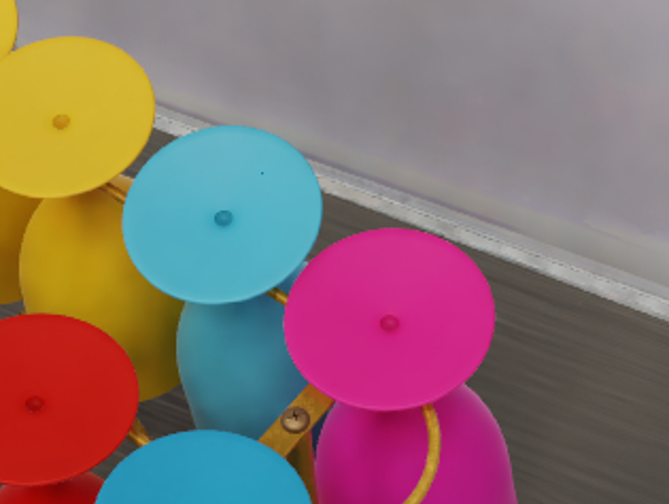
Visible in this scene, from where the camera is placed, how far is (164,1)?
50.20 inches

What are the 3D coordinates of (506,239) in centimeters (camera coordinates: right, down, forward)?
(9.7, -0.7, 129.8)

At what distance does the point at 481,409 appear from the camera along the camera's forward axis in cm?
90.3

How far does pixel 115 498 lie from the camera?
2.579 feet

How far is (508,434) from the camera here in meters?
1.19

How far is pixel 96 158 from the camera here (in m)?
0.87

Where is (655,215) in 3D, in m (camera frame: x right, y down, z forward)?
(0.171, -0.020, 1.233)

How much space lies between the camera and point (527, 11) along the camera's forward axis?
3.767ft

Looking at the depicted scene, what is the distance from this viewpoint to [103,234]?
3.048 ft

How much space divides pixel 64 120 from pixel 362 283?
14.1 centimetres

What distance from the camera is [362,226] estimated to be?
4.170 feet

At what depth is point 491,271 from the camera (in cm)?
125.1

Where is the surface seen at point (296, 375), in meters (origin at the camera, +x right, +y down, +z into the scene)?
(-0.015, 0.049, 0.915)
